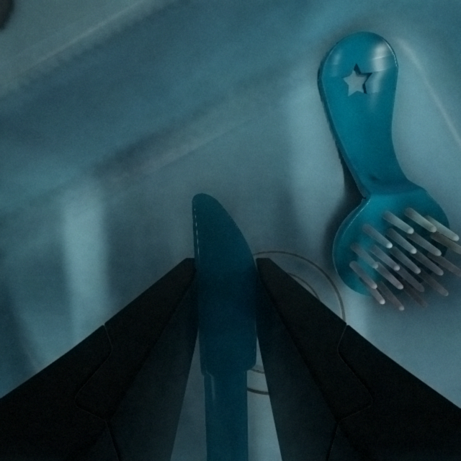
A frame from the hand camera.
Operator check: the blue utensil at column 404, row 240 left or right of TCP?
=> right
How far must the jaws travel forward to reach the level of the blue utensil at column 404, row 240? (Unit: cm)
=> 0.6 cm
